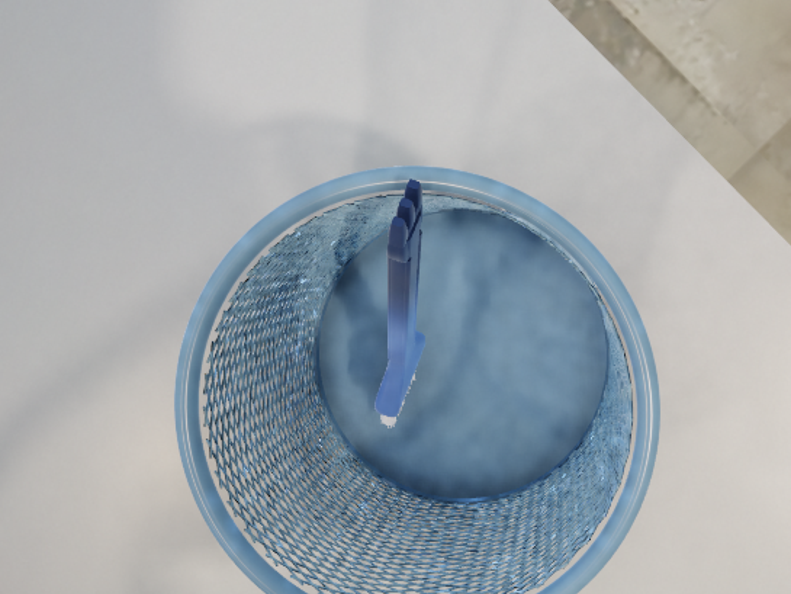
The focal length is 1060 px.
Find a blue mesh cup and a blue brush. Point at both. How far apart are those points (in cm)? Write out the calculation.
Blue mesh cup: pixel (523, 334), depth: about 28.1 cm
Blue brush: pixel (414, 343), depth: about 25.1 cm
Difference across the image: about 2.8 cm
Depth difference = 28.1 - 25.1 = 3.0 cm
Straight-line distance = sqrt(difference across the image^2 + depth difference^2) = sqrt(2.8^2 + 3.0^2) = 4.1 cm
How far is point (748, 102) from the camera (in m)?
1.275
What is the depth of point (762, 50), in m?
1.265
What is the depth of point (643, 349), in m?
0.185
